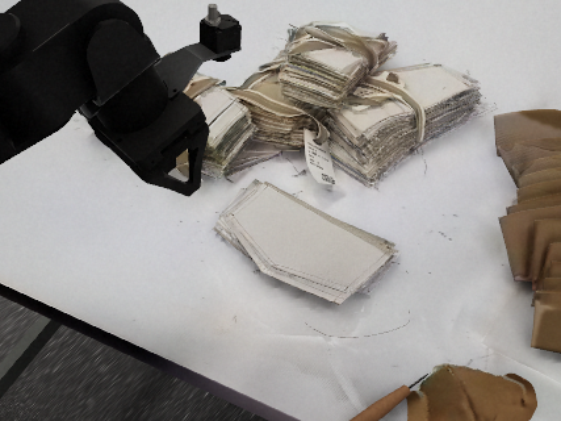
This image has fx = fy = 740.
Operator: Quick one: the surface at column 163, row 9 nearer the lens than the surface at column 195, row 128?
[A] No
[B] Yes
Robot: A
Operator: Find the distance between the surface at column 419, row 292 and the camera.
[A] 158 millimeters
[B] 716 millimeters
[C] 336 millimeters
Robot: B
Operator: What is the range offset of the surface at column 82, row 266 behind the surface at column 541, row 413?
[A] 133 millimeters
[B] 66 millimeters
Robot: A
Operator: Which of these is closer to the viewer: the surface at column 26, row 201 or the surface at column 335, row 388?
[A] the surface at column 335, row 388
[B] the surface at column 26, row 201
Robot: A
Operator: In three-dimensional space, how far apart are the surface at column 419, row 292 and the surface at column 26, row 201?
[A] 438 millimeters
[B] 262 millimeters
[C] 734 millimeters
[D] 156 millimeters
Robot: A
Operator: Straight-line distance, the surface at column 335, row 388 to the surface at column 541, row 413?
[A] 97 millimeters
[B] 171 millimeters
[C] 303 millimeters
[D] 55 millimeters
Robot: B
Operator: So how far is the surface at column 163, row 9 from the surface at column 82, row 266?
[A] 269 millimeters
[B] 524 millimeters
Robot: B
